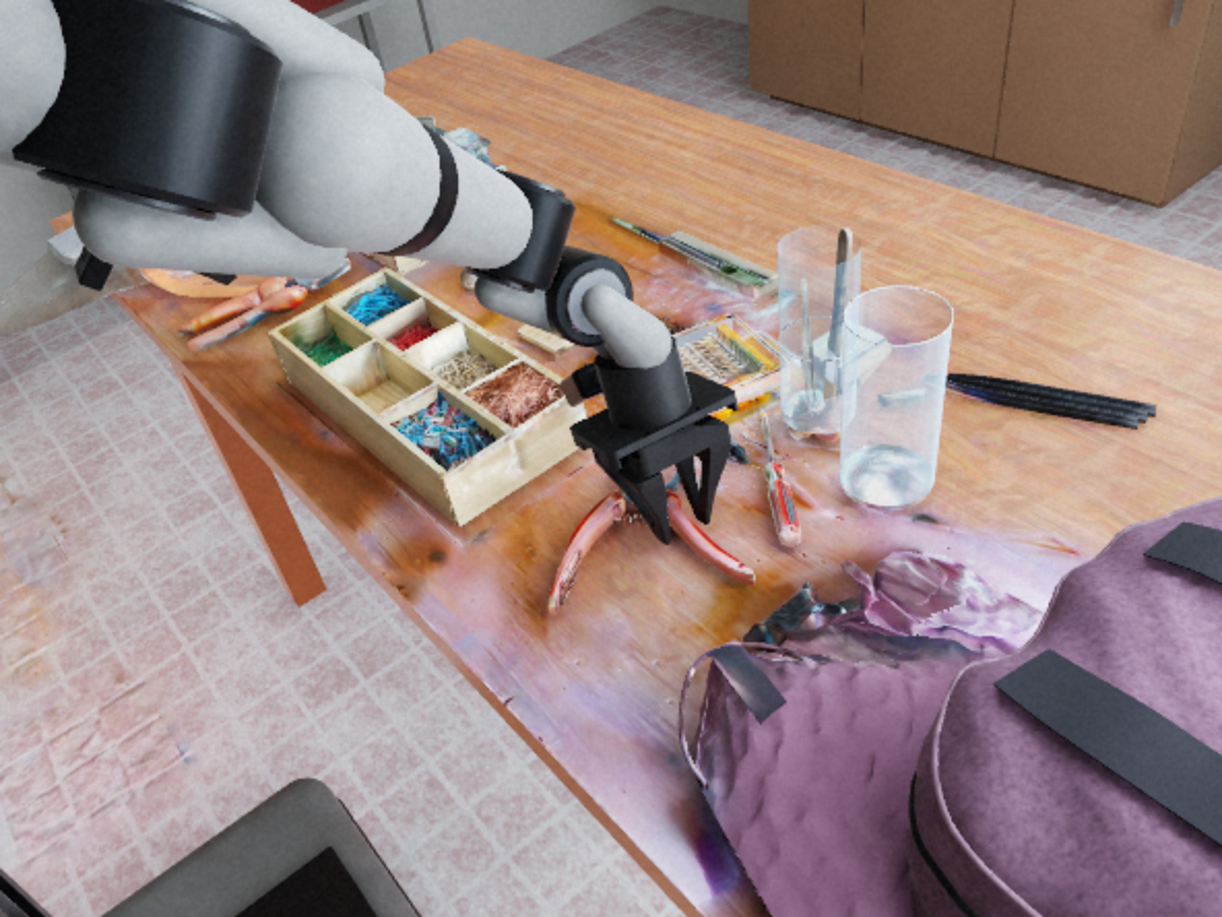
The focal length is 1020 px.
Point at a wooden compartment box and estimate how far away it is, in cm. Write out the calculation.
Pixel: (382, 366)
Edges: (370, 452), (478, 325)
Span in pixels = √((478 - 370)² + (452 - 325)²) = 167 px
Real span ≈ 14.8 cm
Depth = focal length · real span / span in pixels = 1020 · 14.8 / 167 = 90.4 cm
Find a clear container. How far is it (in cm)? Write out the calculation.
Pixel: (886, 385)
Edges: (888, 509), (900, 285)
Span in pixels = √((900 - 888)² + (509 - 285)²) = 224 px
Real span ≈ 15.9 cm
Depth = focal length · real span / span in pixels = 1020 · 15.9 / 224 = 72.4 cm
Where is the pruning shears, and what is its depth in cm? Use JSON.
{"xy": [603, 509], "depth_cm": 77.1}
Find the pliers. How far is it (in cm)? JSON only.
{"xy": [287, 292], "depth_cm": 108.6}
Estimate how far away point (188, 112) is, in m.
0.34
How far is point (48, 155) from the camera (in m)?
0.34
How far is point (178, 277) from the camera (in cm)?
118.4
